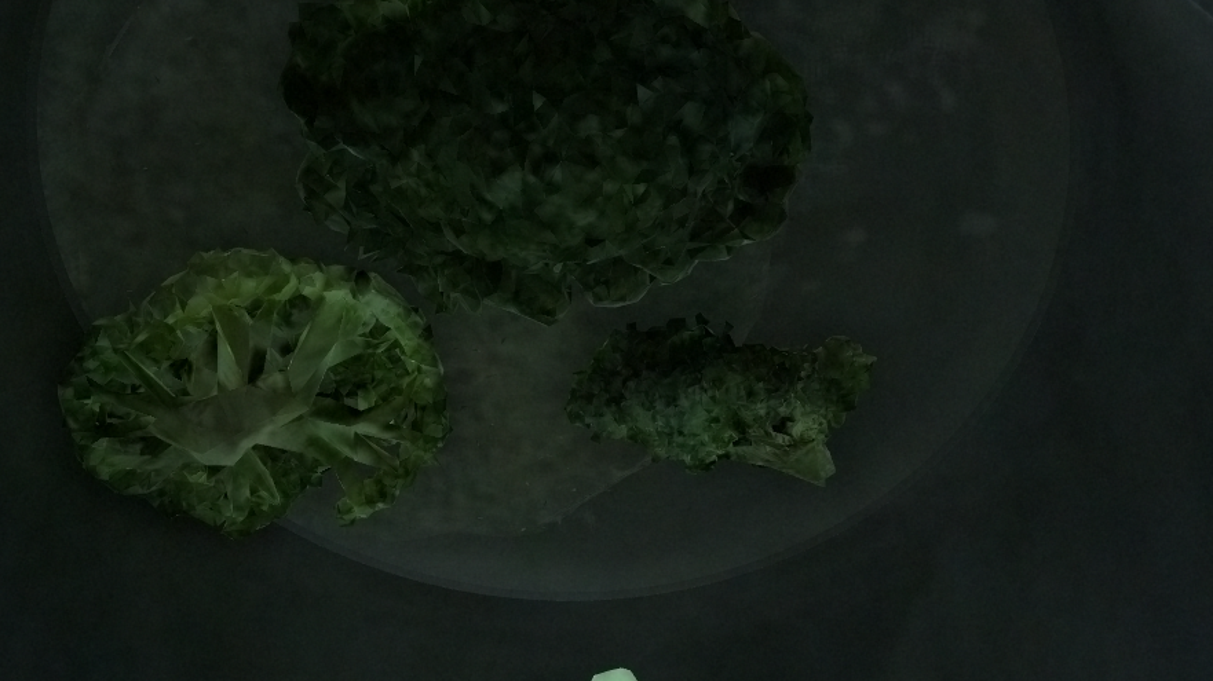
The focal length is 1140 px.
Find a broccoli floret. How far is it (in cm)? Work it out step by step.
Location: (678, 373)
Edges: (572, 373), (845, 417)
Apparent size = sqrt((845 - 572)^2 + (417 - 373)^2) = 277 px
Physical size: about 5.0 cm
Distance from the camera = focal length * physical size / apparent size = 1140 * 5.0 / 277 = 20.6 cm
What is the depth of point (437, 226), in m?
0.15
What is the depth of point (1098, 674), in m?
0.18
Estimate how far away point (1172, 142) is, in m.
0.16
